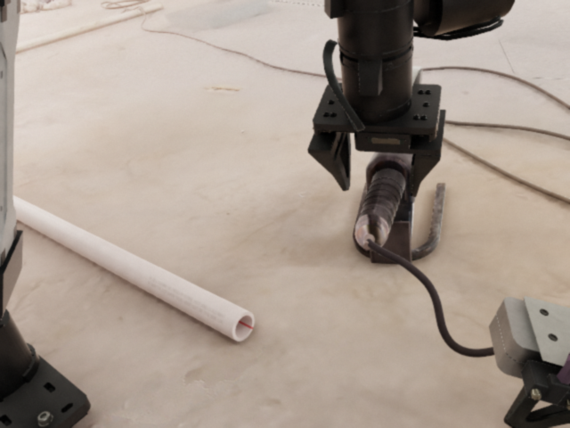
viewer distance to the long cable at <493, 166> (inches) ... 28.8
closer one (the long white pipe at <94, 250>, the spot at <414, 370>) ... spot at <414, 370>
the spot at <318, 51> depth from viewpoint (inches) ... 57.5
